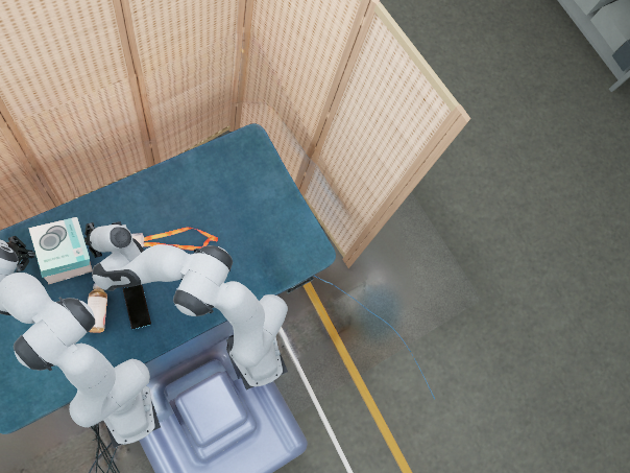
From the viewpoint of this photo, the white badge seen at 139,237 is 2.41 m away.
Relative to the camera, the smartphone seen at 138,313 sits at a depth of 2.31 m.
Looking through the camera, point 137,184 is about 2.48 m away.
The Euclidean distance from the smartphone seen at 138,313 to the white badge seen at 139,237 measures 0.30 m.
